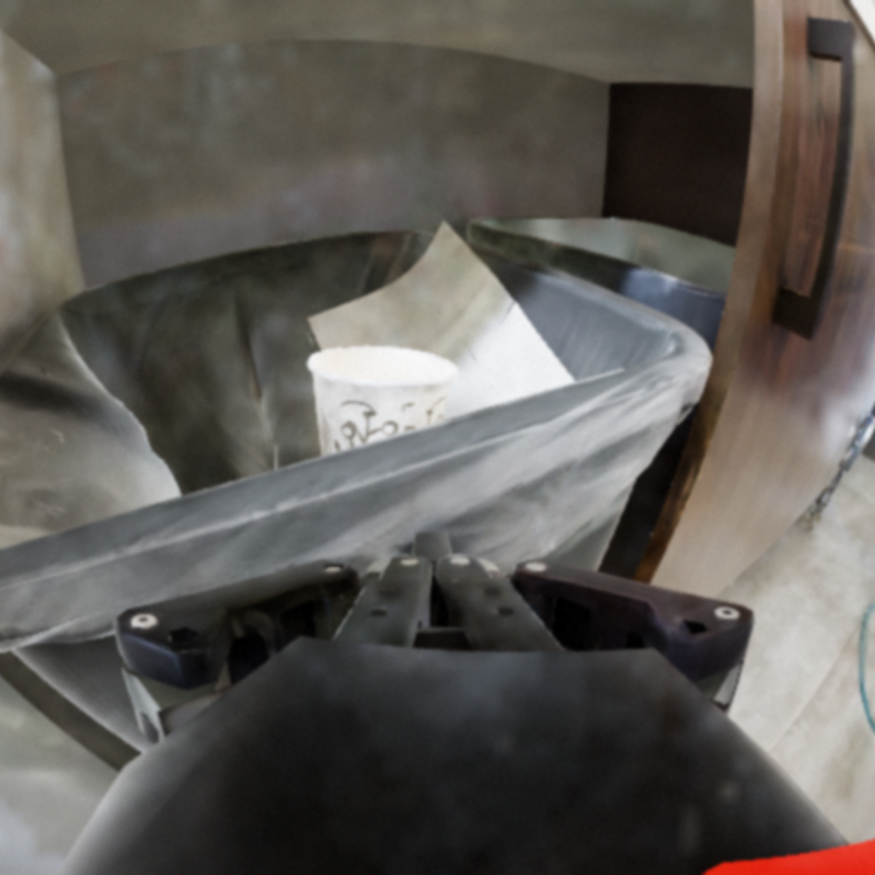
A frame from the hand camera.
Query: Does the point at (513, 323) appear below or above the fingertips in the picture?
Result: In the picture, the point at (513, 323) is above the fingertips.
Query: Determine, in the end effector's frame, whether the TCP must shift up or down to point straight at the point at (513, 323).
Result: To aim directly at the point at (513, 323), the end effector must shift, in its own frame, up.
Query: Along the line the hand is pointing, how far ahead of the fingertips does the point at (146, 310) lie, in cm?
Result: About 25.6 cm.
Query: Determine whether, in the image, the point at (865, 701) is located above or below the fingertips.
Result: In the image, the point at (865, 701) is below the fingertips.
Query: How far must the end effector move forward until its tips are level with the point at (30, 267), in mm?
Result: About 175 mm, forward only.
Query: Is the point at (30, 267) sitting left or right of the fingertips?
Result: Hmm, left.
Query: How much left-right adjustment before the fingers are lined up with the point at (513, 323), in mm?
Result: Something like 65 mm to the right.
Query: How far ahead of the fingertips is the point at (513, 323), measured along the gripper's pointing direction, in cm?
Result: Estimated 17.9 cm.
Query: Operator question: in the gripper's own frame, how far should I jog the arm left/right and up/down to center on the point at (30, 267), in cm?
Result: It's 36.5 cm to the left and 18.8 cm up in the gripper's frame.
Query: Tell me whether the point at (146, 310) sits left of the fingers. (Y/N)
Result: Y
